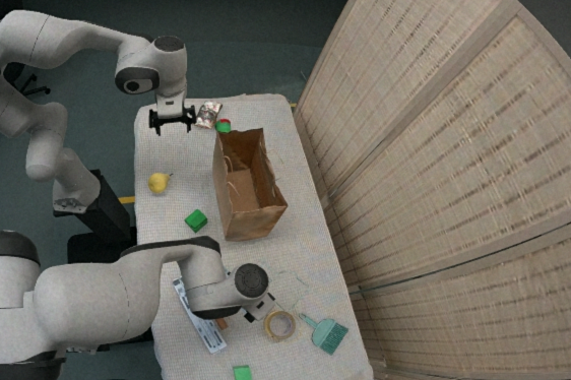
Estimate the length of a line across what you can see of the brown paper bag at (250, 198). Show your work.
Actual span ≈ 36.4 cm
Endpoints: (244, 131), (255, 238)
Span in pixels = √((255 - 244)² + (238 - 131)²) = 108 px
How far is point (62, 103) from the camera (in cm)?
150.2
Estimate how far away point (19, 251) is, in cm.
19.4
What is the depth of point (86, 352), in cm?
59.1
